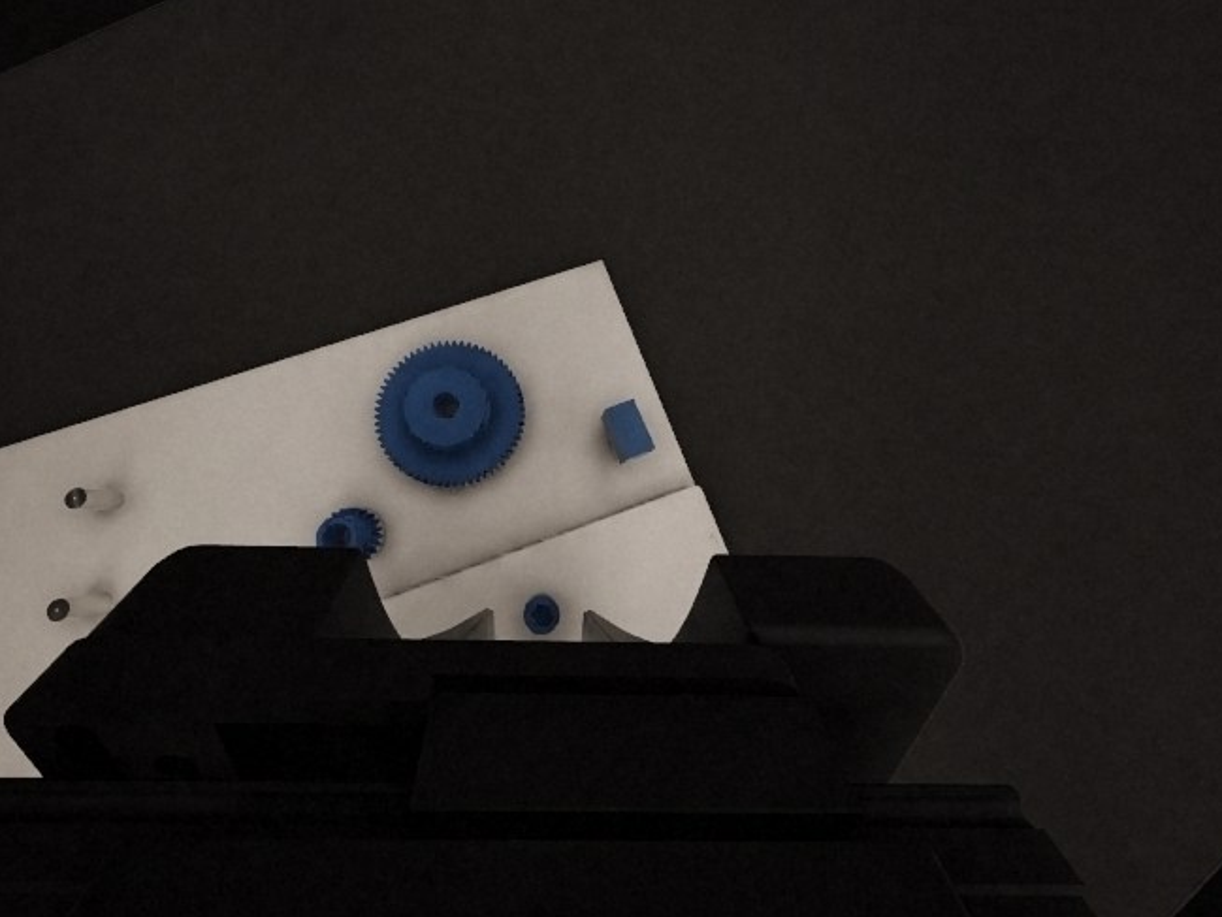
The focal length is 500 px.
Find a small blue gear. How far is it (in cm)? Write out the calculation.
Pixel: (364, 520)
Edges: (324, 522), (381, 538)
Size in the image = √((381 - 324)² + (538 - 522)²) = 59 px
Physical size ≈ 2.3 cm
Distance = focal length × physical size / size in the image = 500 × 2.3 / 59 = 19.5 cm
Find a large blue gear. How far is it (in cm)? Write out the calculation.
Pixel: (418, 422)
Edges: (374, 414), (524, 414)
Size in the image = 524 - 374 = 150 px
Physical size ≈ 6.2 cm
Distance = focal length × physical size / size in the image = 500 × 6.2 / 150 = 20.7 cm
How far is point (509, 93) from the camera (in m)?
0.265
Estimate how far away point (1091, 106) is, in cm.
27.2
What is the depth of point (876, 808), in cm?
3.8
